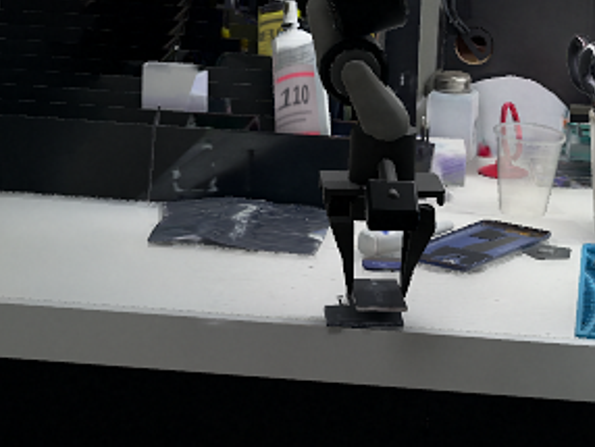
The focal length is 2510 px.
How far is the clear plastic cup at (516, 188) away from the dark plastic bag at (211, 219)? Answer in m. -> about 0.31 meters
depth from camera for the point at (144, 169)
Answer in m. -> about 2.49 meters
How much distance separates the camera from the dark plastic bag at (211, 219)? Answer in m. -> about 2.40 meters
